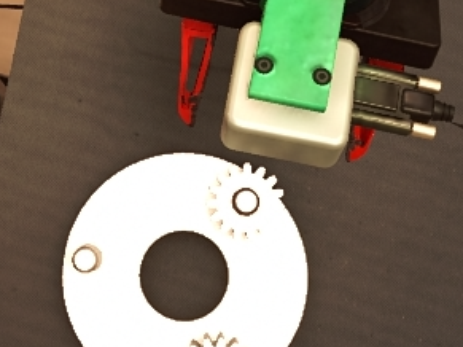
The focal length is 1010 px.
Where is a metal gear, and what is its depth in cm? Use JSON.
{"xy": [261, 183], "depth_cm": 54.4}
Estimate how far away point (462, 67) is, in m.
0.58
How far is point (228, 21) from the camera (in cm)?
39.3
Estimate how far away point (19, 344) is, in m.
0.57
